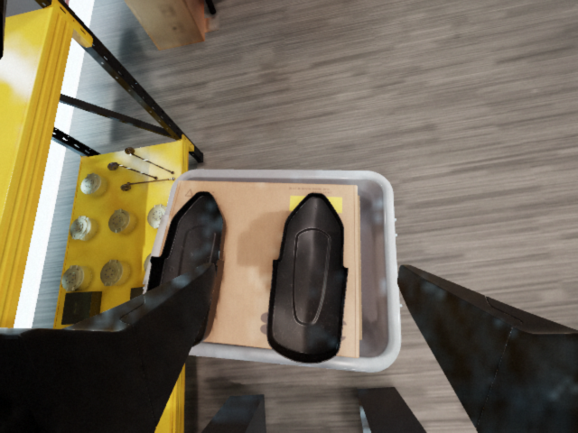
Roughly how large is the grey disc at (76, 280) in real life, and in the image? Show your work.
Real size ≈ 9.4 cm
Endpoints: (76, 265), (76, 290)
Size in the image = 290 - 265 = 25 px
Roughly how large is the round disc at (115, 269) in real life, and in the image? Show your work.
Real size ≈ 9.6 cm
Endpoints: (115, 259), (115, 285)
Size in the image = 285 - 259 = 26 px
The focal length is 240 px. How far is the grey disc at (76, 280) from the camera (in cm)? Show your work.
Depth = focal length × real size / size in the image = 240 × 9.4 / 25 = 90.2 cm
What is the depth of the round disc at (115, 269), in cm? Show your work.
Depth = focal length × real size / size in the image = 240 × 9.6 / 26 = 88.6 cm
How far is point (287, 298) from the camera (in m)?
0.469
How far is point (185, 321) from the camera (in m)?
0.084
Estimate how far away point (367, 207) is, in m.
0.700
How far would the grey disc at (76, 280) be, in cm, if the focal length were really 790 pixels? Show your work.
Depth = focal length × real size / size in the image = 790 × 9.4 / 25 = 297.0 cm
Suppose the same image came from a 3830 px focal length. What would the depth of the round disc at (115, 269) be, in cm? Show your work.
Depth = focal length × real size / size in the image = 3830 × 9.6 / 26 = 1414.2 cm
